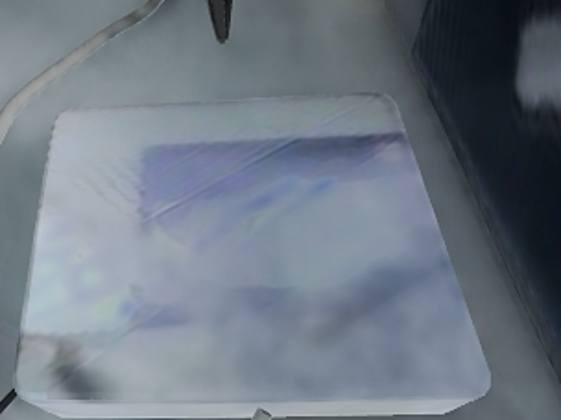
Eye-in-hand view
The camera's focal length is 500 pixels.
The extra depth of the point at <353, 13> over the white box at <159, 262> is 129 millimeters.
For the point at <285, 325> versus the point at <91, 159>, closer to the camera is the point at <285, 325>.
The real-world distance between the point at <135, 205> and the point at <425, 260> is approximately 100 millimeters.
